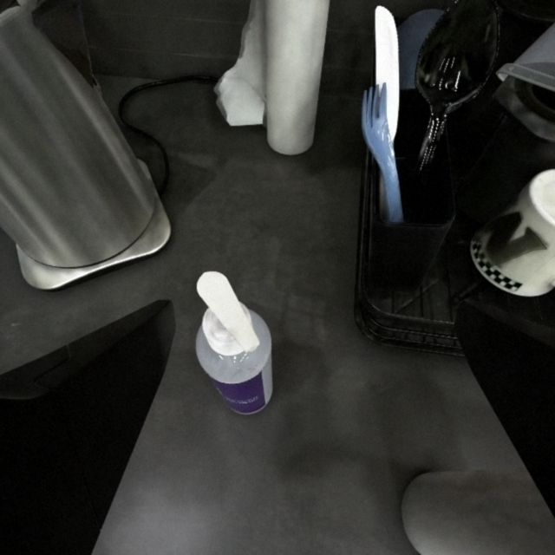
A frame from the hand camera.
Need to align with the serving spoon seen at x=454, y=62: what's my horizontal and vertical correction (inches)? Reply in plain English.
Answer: The end effector points straight at the serving spoon seen at x=454, y=62 after shifting 5.0 inches right and 3.6 inches up.
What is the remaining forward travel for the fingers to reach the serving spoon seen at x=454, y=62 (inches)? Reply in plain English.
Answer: The along-axis distance from the fingertips to the serving spoon seen at x=454, y=62 works out to 9.3 inches.
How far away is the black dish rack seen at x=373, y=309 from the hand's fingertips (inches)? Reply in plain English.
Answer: The distance from the fingertips to the black dish rack seen at x=373, y=309 is 6.0 inches.
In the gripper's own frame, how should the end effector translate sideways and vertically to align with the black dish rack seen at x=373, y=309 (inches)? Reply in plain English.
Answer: To center the black dish rack seen at x=373, y=309 on the tool axis, the gripper moves 2.1 inches right and 2.7 inches down.
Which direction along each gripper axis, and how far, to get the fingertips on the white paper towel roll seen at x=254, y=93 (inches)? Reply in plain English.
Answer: Reaching the white paper towel roll seen at x=254, y=93 means the fingers travel 1.7 inches left, 3.1 inches up and 16.3 inches forward.
